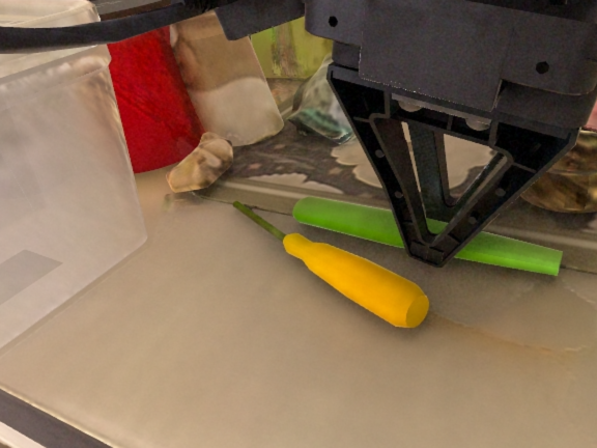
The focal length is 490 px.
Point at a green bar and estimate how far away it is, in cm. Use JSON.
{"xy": [342, 215], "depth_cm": 20.2}
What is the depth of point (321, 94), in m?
0.29
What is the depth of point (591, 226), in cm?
18.7
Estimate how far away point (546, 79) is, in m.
0.09
